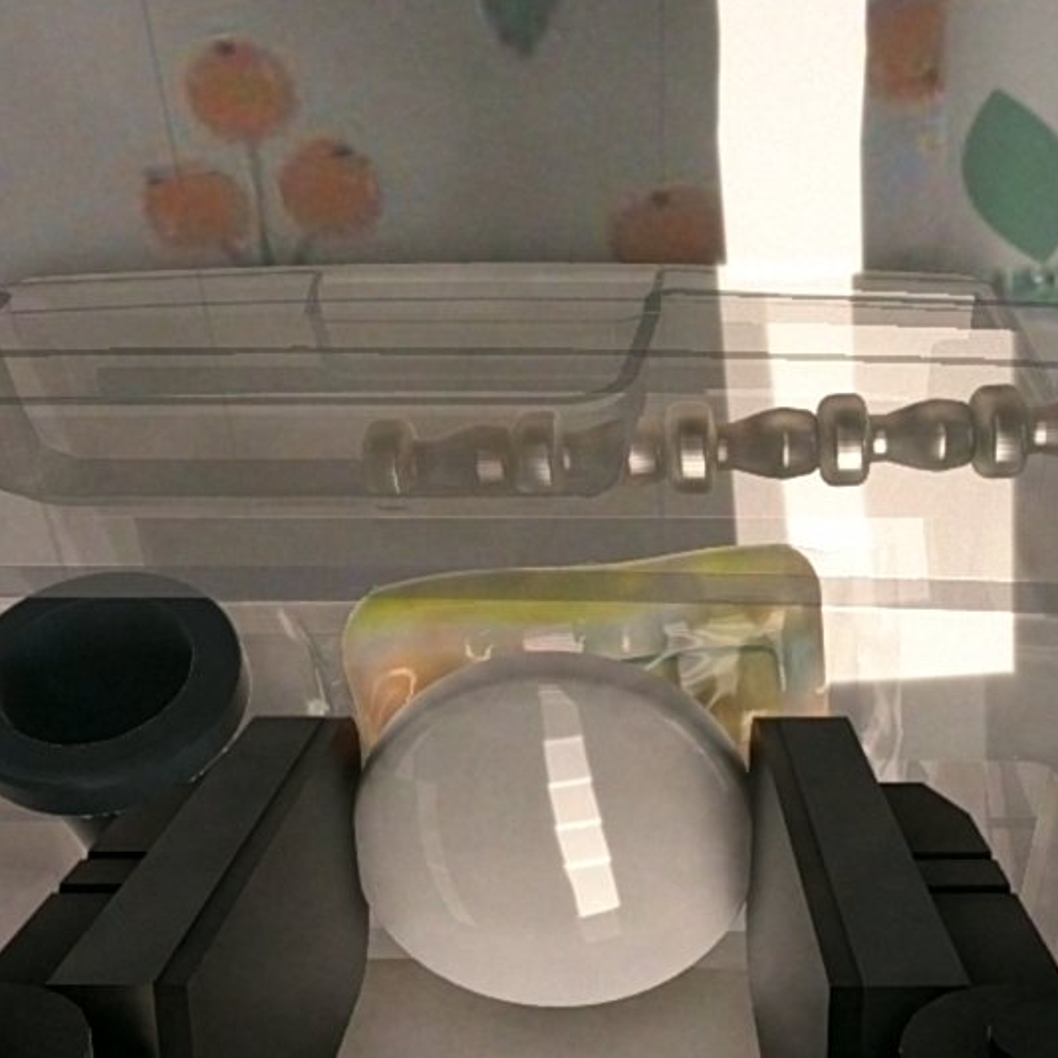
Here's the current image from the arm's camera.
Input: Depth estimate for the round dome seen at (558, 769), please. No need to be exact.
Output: 4 inches
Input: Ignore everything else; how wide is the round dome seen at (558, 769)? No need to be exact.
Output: 1 inch
